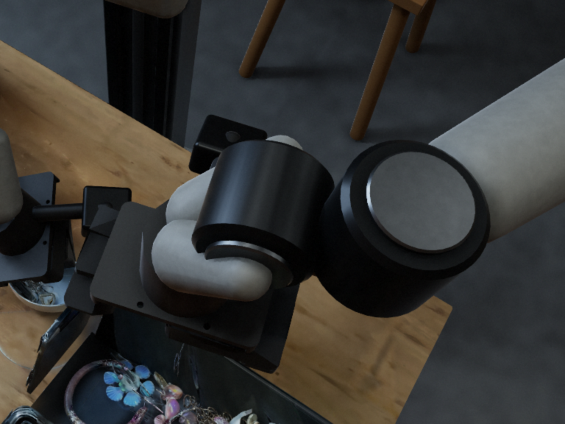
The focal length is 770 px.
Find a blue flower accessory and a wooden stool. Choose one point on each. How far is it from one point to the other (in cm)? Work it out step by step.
Blue flower accessory: at (112, 391), depth: about 67.0 cm
Wooden stool: at (400, 8), depth: about 142.5 cm
Offset in the image plane: about 70.4 cm
Depth offset = 142.5 - 67.0 = 75.5 cm
Straight-line distance = sqrt(offset in the image plane^2 + depth offset^2) = sqrt(70.4^2 + 75.5^2) = 103.2 cm
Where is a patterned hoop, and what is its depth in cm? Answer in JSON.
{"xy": [70, 409], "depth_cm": 64.9}
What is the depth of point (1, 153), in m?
0.609
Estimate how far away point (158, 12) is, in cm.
70.6
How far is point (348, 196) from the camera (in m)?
0.313
